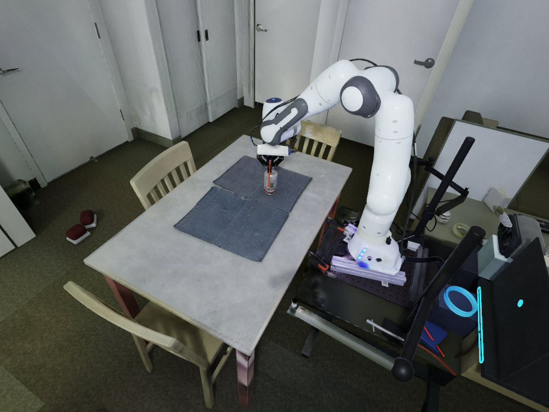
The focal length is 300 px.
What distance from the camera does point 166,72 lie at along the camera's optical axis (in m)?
2.744

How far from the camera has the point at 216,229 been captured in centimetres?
131.8

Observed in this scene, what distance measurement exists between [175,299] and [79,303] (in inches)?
45.84

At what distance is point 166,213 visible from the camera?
4.508ft

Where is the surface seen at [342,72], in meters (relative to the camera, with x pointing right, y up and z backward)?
(0.202, 0.397, -0.883)

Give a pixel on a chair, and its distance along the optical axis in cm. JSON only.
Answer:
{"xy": [197, 346], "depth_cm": 123.0}

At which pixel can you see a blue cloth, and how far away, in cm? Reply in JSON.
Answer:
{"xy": [239, 218], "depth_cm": 137.5}

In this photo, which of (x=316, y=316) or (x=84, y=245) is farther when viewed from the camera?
(x=84, y=245)

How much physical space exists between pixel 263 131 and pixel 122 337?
1428 mm

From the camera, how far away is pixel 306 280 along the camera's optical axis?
3.846ft

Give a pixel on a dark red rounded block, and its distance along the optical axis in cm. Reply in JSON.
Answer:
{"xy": [82, 231], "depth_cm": 214.9}

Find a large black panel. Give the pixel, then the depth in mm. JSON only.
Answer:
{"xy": [537, 343], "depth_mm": 708}

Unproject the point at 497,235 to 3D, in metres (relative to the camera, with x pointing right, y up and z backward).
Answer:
(0.832, -0.112, -1.094)

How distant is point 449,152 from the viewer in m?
2.184

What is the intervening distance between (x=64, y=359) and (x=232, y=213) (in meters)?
1.219

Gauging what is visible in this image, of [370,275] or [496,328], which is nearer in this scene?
[496,328]

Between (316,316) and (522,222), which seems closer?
(316,316)

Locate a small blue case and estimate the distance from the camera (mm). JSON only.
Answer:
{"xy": [431, 327], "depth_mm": 1032}

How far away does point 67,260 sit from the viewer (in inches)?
80.39

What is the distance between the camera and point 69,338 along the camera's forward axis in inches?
65.21

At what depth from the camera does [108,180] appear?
2.740 meters

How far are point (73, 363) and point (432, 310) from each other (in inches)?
69.60
